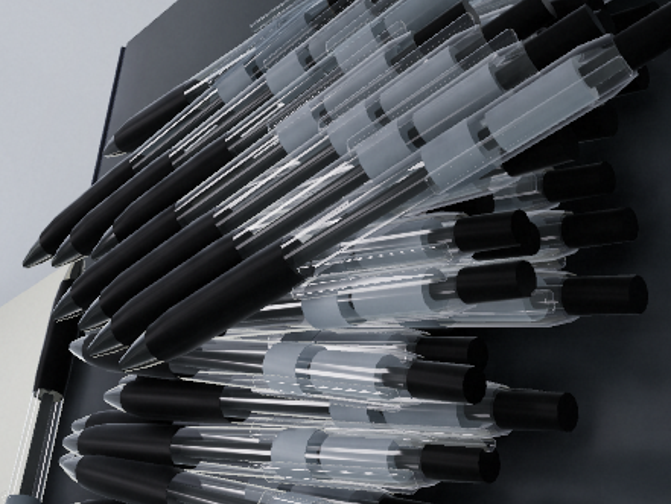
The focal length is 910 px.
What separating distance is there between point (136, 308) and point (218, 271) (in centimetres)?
2.6

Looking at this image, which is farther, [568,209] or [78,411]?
[78,411]

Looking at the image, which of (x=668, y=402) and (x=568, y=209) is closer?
(x=668, y=402)

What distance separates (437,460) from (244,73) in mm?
115

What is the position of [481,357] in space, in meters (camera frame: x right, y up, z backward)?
(0.026, -0.019, -0.169)

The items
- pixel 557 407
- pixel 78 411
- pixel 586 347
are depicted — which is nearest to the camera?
pixel 557 407

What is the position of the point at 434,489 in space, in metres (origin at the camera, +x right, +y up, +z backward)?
(0.019, -0.046, -0.181)

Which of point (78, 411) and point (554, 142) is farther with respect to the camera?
point (78, 411)

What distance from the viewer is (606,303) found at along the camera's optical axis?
0.15m

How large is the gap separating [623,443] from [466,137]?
0.191 feet

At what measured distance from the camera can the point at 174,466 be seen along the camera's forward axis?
0.21 metres

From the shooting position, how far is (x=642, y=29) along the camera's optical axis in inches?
5.78

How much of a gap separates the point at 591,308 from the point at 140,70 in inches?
10.71

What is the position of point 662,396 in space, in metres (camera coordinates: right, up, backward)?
(0.055, -0.024, -0.158)

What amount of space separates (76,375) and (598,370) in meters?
0.19

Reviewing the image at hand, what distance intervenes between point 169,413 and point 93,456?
0.093ft

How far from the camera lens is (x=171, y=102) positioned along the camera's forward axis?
0.923 ft

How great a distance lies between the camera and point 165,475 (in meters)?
0.21

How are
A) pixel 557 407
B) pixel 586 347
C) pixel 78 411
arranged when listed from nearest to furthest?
pixel 557 407 → pixel 586 347 → pixel 78 411

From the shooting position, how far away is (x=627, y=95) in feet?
0.64

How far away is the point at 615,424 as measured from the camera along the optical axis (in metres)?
0.16

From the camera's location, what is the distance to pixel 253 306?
0.19 m

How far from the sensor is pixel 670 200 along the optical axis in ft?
0.57
